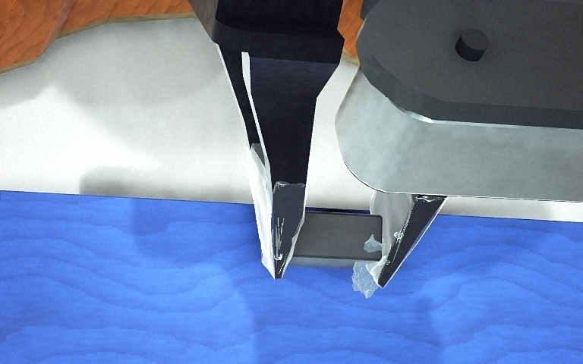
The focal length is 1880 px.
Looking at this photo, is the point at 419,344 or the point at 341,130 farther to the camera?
the point at 419,344

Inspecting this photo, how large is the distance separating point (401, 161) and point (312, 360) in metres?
0.143

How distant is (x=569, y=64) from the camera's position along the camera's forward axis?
1.185 feet

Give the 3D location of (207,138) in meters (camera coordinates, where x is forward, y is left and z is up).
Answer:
(0.561, 0.025, 0.013)

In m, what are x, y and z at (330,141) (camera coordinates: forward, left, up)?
(0.575, -0.012, 0.012)

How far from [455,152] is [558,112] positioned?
0.021 meters

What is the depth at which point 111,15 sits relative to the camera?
55.7 cm

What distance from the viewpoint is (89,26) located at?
55.7 centimetres

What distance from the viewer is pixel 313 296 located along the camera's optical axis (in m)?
0.494

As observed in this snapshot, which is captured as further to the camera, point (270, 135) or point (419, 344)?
point (419, 344)

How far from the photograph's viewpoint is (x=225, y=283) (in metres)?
0.486

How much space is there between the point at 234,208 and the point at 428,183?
13.1 centimetres

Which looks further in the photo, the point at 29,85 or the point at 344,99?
the point at 29,85

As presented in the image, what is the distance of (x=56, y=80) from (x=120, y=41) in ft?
0.081

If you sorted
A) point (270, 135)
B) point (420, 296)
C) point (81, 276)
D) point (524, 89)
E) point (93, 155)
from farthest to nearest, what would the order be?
point (93, 155), point (420, 296), point (81, 276), point (270, 135), point (524, 89)

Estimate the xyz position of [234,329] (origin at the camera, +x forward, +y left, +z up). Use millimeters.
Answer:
(485, 15, -38)

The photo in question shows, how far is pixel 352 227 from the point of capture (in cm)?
47.7

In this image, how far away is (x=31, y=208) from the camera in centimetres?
47.2

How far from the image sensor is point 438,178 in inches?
14.38

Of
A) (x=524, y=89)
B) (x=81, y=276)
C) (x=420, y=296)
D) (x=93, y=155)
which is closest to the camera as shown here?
(x=524, y=89)

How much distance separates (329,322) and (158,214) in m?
0.054

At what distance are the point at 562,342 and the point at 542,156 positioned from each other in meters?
0.161

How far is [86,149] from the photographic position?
1.795 feet
